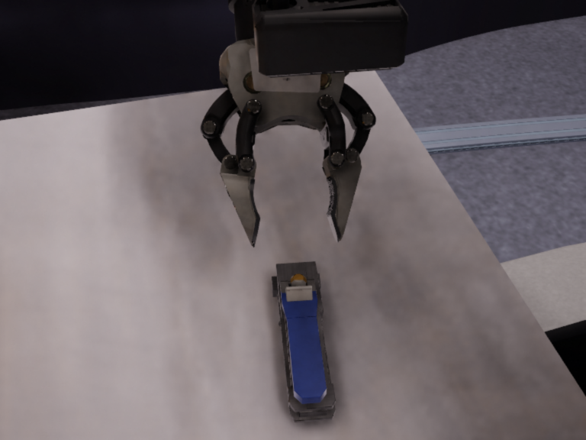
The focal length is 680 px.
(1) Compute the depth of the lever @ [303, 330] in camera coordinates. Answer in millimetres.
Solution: About 400 millimeters from the camera.
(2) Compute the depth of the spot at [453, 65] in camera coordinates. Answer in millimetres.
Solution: About 1863 millimeters from the camera.
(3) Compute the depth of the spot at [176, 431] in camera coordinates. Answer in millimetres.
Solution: About 381 millimeters from the camera.
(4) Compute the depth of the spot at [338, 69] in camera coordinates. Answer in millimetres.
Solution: About 308 millimeters from the camera.
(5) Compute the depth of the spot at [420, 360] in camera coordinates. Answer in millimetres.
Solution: About 417 millimeters from the camera.
